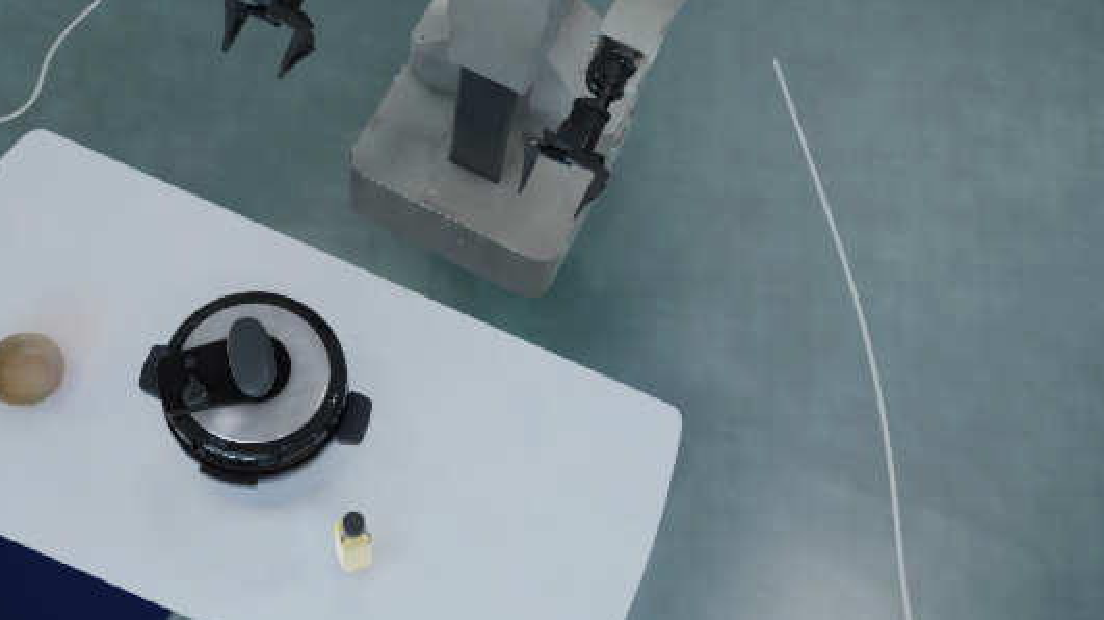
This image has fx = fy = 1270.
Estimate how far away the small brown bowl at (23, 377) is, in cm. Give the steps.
True size ≈ 11.2 cm
Edge pixels: (23, 333), (23, 407)
Apparent size = 407 − 333 = 74 px
Depth = focal length × true size ÷ apparent size = 1270 × 11.2 ÷ 74 = 192.2 cm
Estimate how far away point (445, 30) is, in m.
2.665
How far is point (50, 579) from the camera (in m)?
2.116
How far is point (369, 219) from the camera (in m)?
2.855
